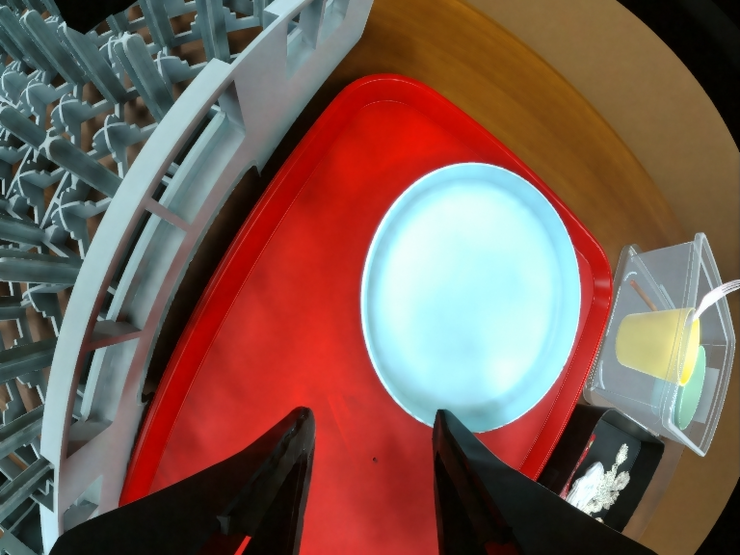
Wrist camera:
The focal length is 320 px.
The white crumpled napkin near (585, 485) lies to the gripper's right.
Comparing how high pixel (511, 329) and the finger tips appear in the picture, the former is higher.
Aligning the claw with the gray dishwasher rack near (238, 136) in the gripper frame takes 64 millimeters left and 94 millimeters up.
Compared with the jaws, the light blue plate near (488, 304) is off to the right.
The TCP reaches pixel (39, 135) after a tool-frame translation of 176 millimeters left, 115 millimeters up and 30 millimeters forward.
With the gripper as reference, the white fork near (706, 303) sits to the right.
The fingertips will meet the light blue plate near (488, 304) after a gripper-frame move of 79 millimeters right, 15 millimeters down and 131 millimeters forward.
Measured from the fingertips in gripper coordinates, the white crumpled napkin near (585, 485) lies 235 millimeters right, 223 millimeters down and 95 millimeters forward.
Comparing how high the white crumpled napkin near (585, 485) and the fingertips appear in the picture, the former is lower.
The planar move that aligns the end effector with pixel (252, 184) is 78 millimeters left and 70 millimeters up.
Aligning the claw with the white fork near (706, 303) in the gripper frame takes 329 millimeters right and 11 millimeters down.
